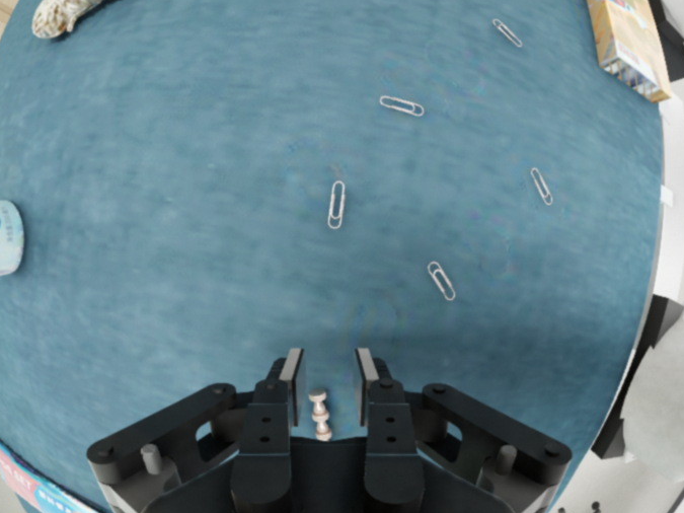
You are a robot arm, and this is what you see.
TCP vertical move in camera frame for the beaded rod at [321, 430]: Down
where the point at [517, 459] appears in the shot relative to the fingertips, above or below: Below
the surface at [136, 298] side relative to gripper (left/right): Left
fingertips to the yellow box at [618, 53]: 13in
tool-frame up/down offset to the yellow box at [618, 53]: 9in up
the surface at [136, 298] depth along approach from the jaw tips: 2in
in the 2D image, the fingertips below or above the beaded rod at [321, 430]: Above
